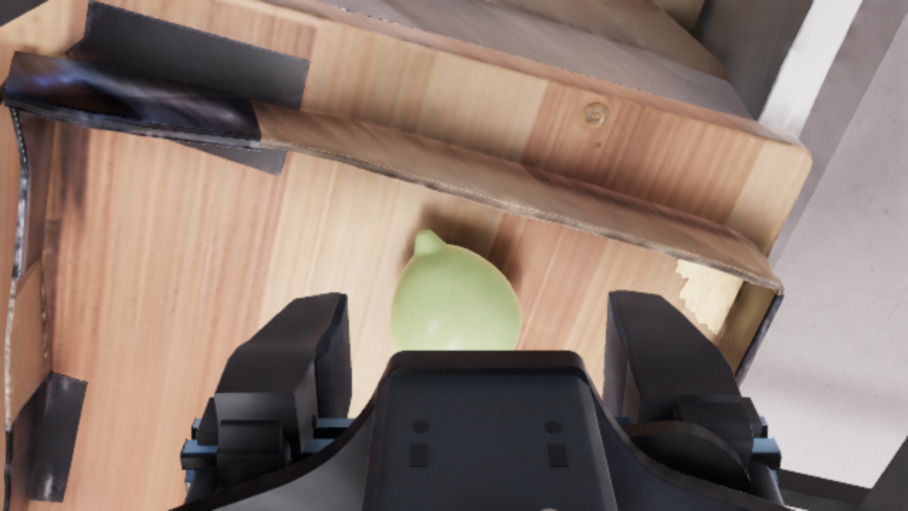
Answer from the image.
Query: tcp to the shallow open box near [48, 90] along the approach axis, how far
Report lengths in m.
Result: 0.040 meters
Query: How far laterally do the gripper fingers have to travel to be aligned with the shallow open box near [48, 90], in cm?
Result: 9.9 centimeters to the left
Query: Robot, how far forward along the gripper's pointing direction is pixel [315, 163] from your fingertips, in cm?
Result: 5.8 centimeters
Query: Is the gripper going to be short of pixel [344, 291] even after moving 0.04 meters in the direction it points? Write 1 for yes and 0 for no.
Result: 1
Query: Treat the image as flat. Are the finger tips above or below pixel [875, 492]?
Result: above
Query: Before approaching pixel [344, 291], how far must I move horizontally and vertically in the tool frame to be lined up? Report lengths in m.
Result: 0.036 meters to the left / 0.025 meters down
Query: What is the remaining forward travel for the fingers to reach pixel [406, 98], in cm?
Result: 5.8 centimeters
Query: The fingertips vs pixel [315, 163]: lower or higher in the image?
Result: lower
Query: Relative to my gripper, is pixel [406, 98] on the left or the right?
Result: left
